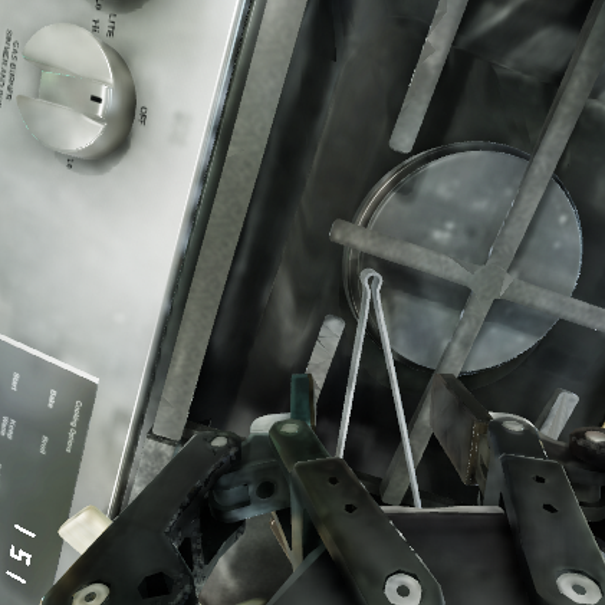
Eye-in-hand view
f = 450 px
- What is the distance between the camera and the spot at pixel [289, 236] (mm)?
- around 253 millimetres
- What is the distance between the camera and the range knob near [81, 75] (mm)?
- around 200 millimetres
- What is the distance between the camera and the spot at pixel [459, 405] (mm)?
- around 137 millimetres
